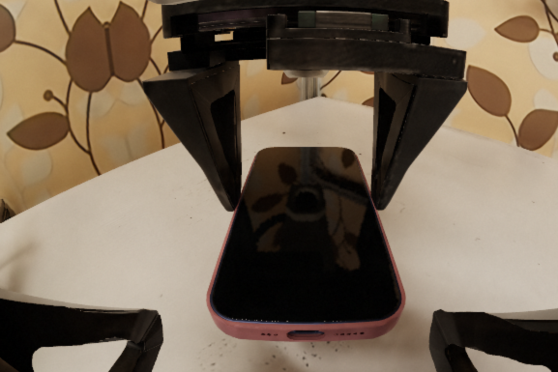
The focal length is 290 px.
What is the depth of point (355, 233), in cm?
12.7
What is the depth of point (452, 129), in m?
0.479
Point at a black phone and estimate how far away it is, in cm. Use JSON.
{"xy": [281, 255], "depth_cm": 11.5}
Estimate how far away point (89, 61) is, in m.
0.333
